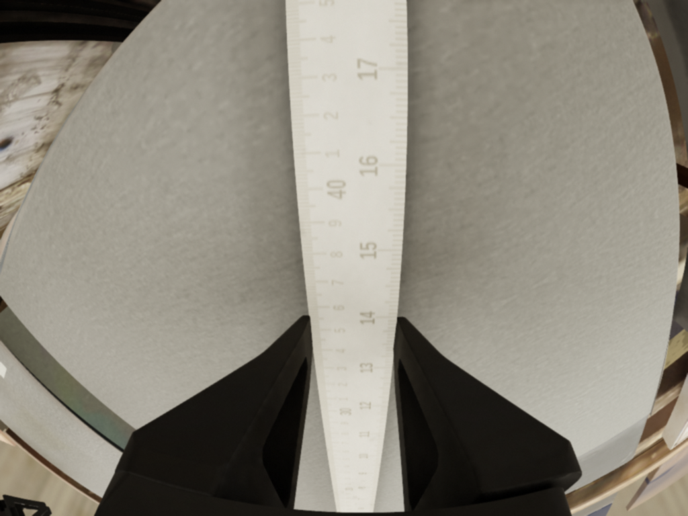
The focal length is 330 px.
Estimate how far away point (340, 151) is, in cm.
8.3
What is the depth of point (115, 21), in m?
0.37
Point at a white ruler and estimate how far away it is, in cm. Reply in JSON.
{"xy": [349, 136], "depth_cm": 8.1}
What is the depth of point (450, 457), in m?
0.05
